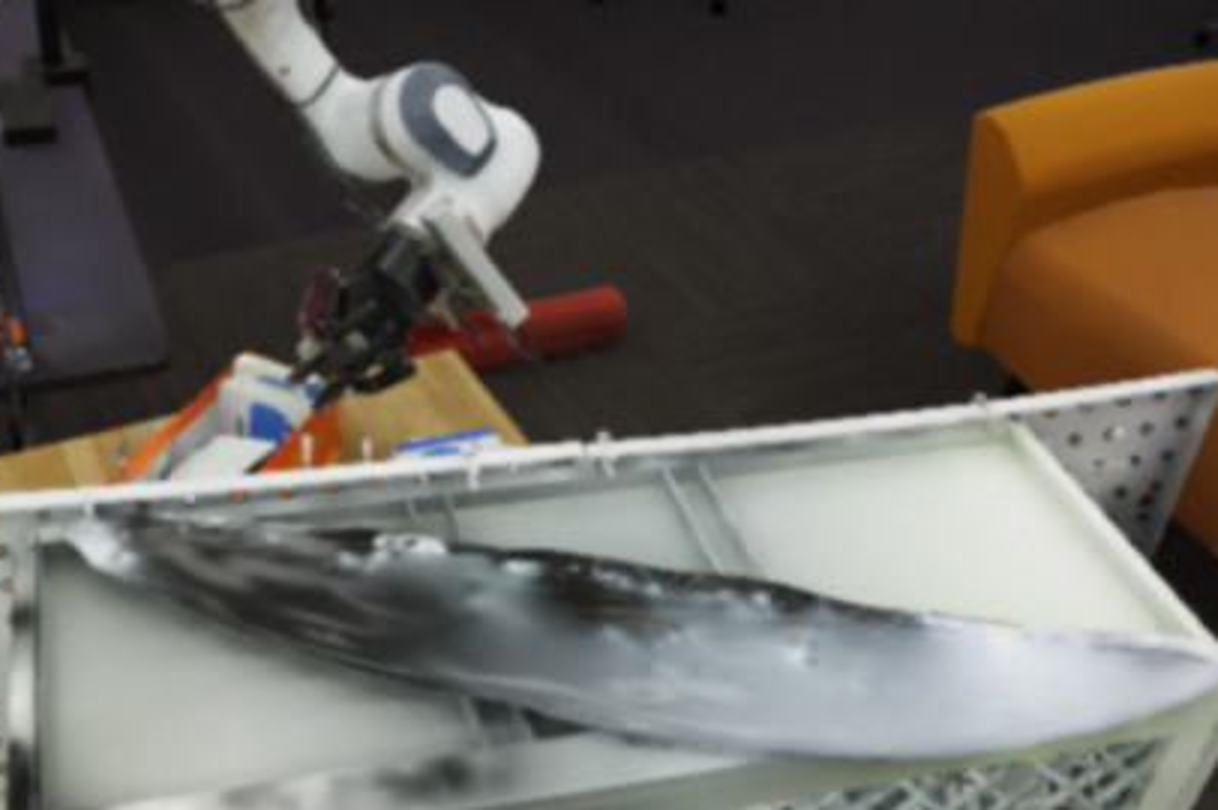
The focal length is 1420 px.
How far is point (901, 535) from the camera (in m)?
0.764
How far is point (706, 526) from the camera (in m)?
0.764
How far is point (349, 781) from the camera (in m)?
0.607
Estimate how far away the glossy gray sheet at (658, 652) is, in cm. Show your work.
True size ≈ 47.8 cm
Opposite edges: (117, 577), (1142, 719)
Apparent size = sqrt((1142 - 117)^2 + (719 - 577)^2) = 1035 px
Depth = focal length * true size / apparent size = 1420 * 47.8 / 1035 = 65.6 cm
